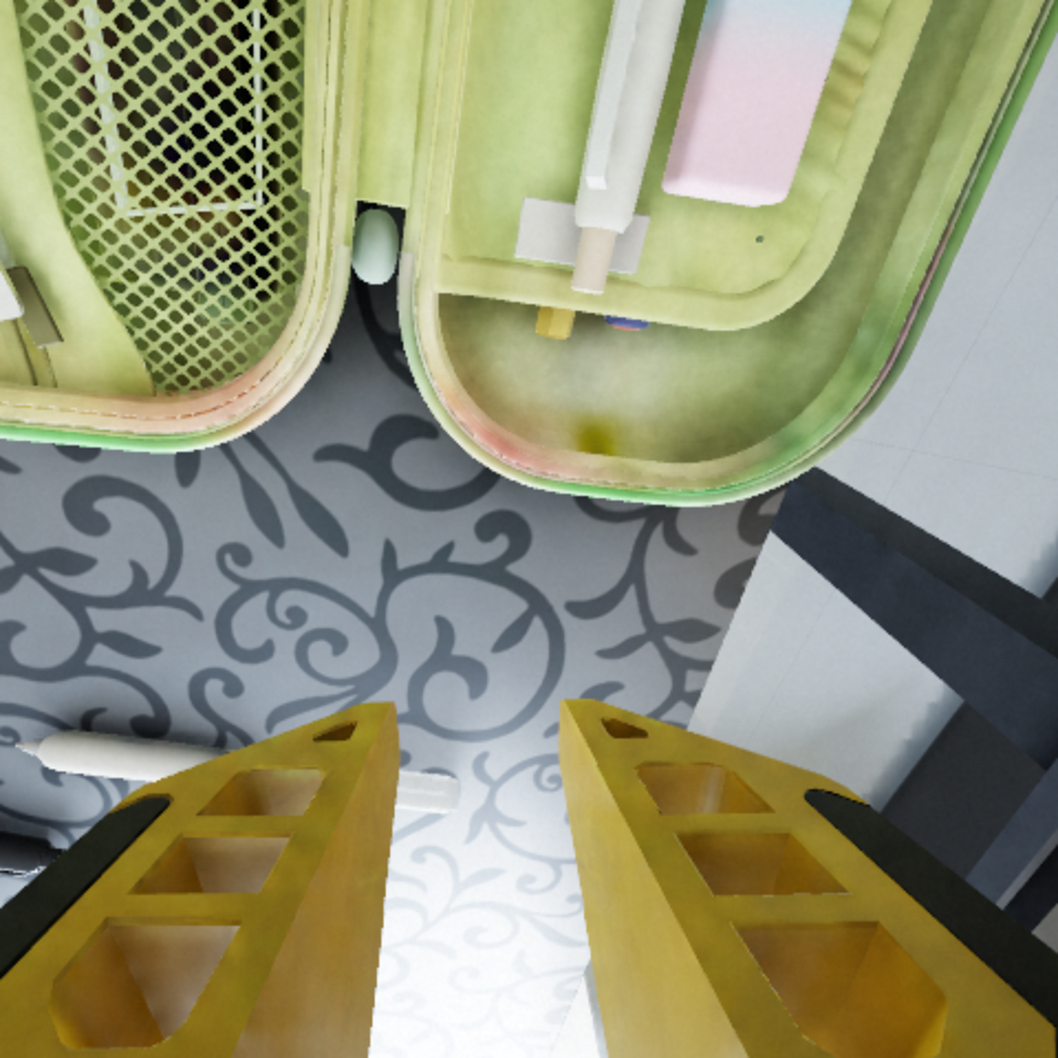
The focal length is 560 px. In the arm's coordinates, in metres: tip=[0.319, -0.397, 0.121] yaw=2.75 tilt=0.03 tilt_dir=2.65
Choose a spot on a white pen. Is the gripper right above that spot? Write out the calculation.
White pen: at (602, 192)
Where the gripper would land: (463, 530)
Offset right in the picture ≈ 0.026 m
Offset up in the picture ≈ 0.078 m
Picture right, in the arm's axes = (cos(yaw), sin(yaw)) = (cos(2.75), sin(2.75)) = (-0.924, 0.382)
Picture up, in the arm's axes = (-sin(yaw), cos(yaw)) = (-0.382, -0.924)
Move = offset right × picture right + offset up × picture up = 0.026 × (-0.924, 0.382) + 0.078 × (-0.382, -0.924) = (-0.054, -0.062) m
New position = tip + move = (0.319, -0.397) + (-0.054, -0.062) = (0.265, -0.459) m
Distance to move = √((-0.054)² + (-0.062)²) = 0.082 m
Lined up (within 0.02 m)? 0.082 ≥ 0.02, so no
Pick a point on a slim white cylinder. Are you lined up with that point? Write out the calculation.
Slim white cylinder: at (142, 752)
Where the gripper would land: (463, 530)
Offset right in the picture ≈ -0.102 m
Offset up in the picture ≈ -0.069 m
Picture right, in the arm's axes = (cos(yaw), sin(yaw)) = (cos(2.75), sin(2.75)) = (-0.924, 0.382)
Picture up, in the arm's axes = (-sin(yaw), cos(yaw)) = (-0.382, -0.924)
Move = offset right × picture right + offset up × picture up = -0.102 × (-0.924, 0.382) + (-0.069) × (-0.382, -0.924) = (0.121, 0.025) m
New position = tip + move = (0.319, -0.397) + (0.121, 0.025) = (0.440, -0.372) m
Distance to move = √(0.121² + 0.025²) = 0.124 m
Lined up (within 0.02 m)? 0.124 ≥ 0.02, so no
